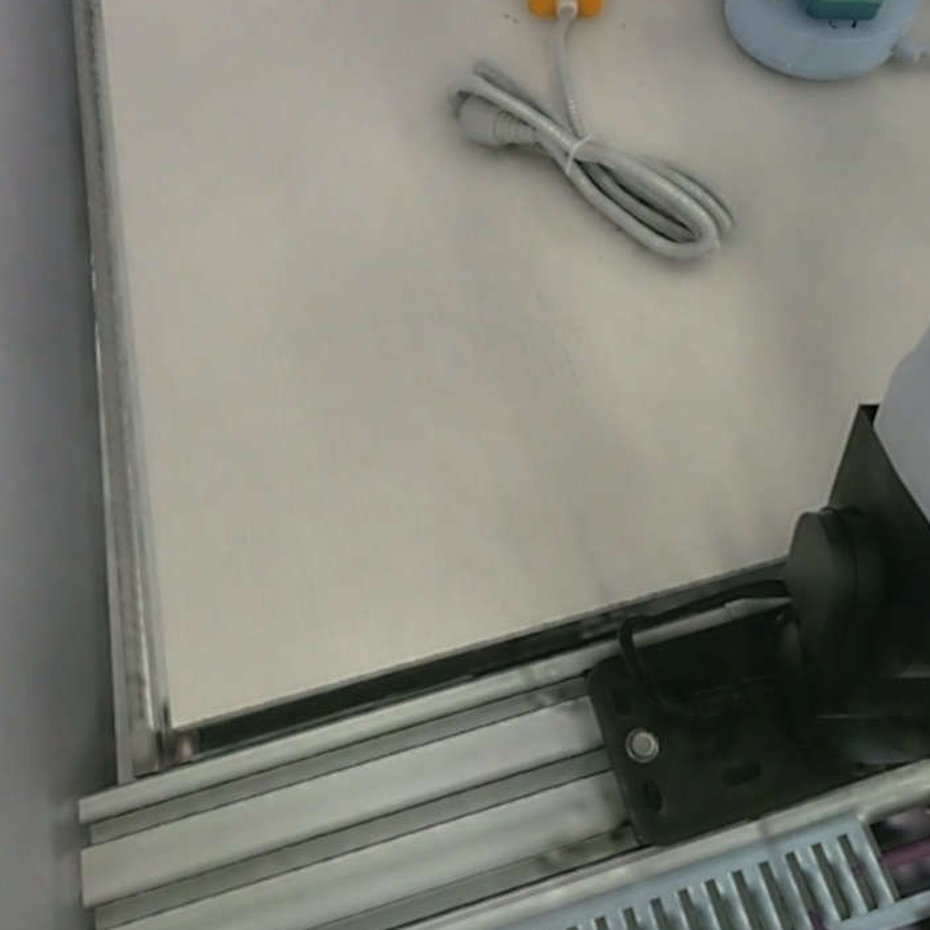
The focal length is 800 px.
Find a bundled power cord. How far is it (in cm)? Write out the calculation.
Position in the image: (545, 128)
Endpoints: (450, 79), (719, 235)
Span in the image = √((719 − 450)² + (235 − 79)²) = 311 px
True span ≈ 17.0 cm
Depth = focal length × true span / span in the image = 800 × 17.0 / 311 = 43.7 cm
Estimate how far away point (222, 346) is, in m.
0.41
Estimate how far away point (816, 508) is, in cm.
37.2
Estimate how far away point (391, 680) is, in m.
0.35
